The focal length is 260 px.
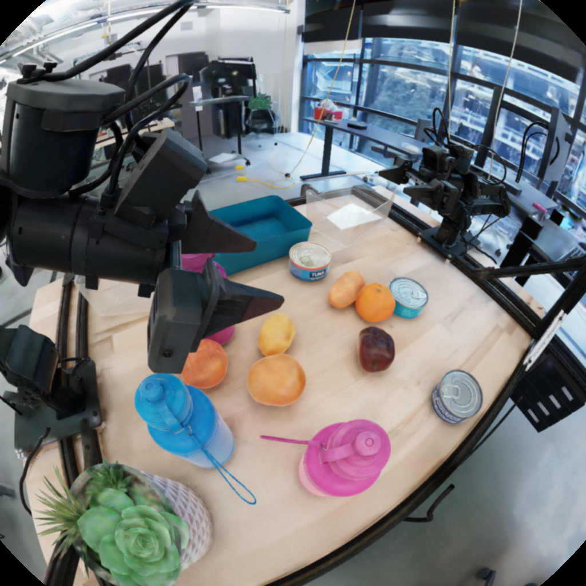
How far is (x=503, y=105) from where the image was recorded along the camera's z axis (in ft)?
2.027

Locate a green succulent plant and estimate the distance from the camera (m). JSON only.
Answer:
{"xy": [126, 533], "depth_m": 0.112}

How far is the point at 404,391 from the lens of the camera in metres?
0.375

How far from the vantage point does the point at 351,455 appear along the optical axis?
0.154 metres

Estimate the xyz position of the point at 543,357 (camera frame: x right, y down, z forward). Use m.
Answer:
(0.611, 0.157, 0.425)

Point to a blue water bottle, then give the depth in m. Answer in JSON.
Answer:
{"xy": [198, 434], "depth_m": 0.201}

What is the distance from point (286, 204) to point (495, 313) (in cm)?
58.3

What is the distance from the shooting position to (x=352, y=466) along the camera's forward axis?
0.497ft

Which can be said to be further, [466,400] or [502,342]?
[502,342]

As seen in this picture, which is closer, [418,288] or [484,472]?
[418,288]

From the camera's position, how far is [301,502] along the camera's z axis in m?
0.261

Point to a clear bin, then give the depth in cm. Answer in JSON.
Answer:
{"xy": [353, 216], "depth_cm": 55.1}

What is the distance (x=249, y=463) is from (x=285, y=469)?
0.158 ft

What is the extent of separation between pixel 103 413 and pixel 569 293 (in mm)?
902

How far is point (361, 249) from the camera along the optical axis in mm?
627

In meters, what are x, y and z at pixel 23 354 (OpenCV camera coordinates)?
(-0.324, 0.074, 0.192)

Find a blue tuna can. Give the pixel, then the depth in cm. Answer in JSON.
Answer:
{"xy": [308, 264], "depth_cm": 51.3}

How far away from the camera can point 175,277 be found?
124mm

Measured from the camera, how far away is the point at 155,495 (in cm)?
16.8

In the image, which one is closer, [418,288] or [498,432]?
[418,288]

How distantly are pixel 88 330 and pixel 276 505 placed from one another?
1.529 feet
